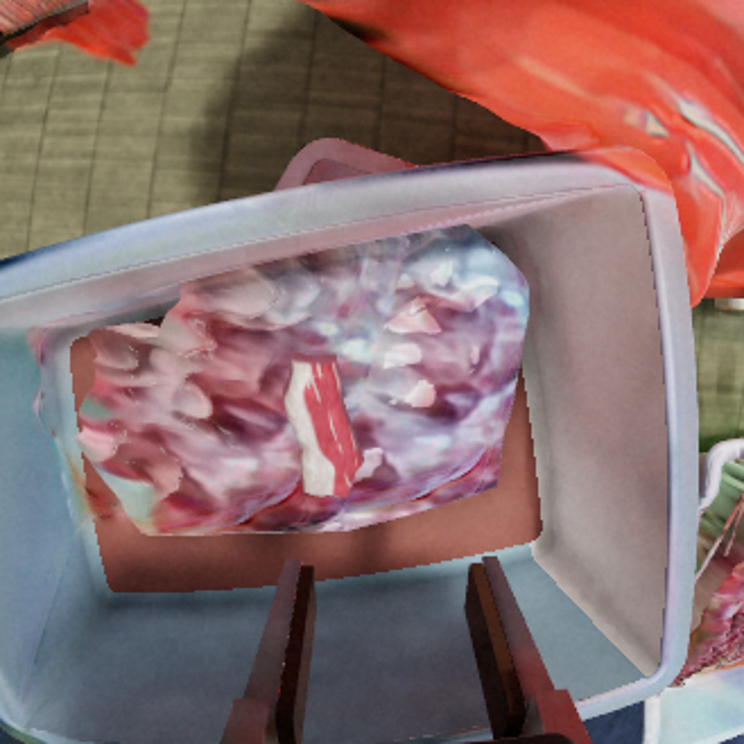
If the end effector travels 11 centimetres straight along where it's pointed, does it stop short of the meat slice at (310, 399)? No.
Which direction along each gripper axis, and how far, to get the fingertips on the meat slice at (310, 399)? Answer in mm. Left by 25 millimetres, up by 23 millimetres, forward by 70 millimetres.
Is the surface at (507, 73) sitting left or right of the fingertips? Right.
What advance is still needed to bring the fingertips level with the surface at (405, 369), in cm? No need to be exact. Around 9 centimetres.
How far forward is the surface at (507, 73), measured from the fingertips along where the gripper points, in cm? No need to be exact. Around 3 centimetres.
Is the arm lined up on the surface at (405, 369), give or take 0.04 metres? Yes.
